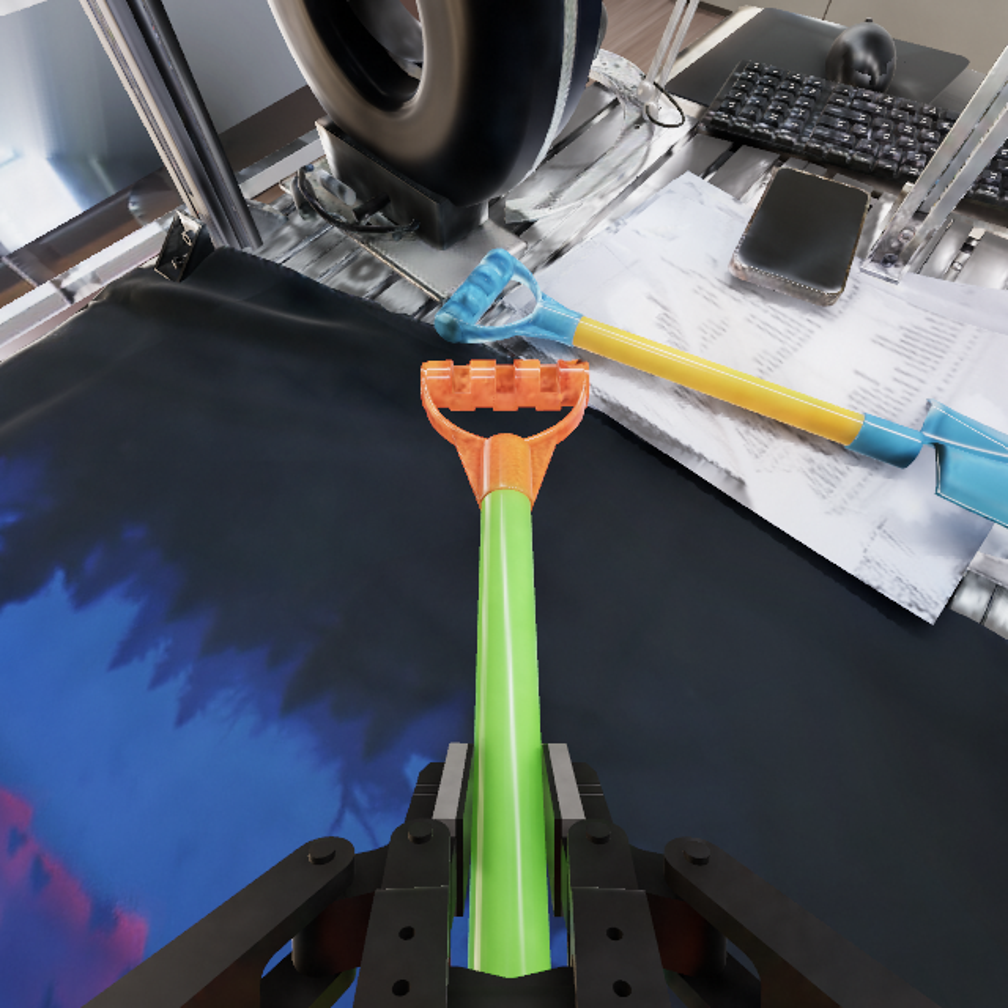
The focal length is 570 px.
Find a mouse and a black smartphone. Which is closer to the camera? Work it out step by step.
Mouse: pixel (851, 57), depth ≈ 53.8 cm
Black smartphone: pixel (813, 251), depth ≈ 40.3 cm
Depths: 40.3 < 53.8
Closer to the camera: black smartphone
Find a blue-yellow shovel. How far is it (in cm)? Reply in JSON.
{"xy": [964, 484], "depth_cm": 28.6}
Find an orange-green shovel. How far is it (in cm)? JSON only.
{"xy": [514, 844], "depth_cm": 13.9}
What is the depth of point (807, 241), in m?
0.408
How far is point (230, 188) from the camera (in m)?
0.395
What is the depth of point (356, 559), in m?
0.316
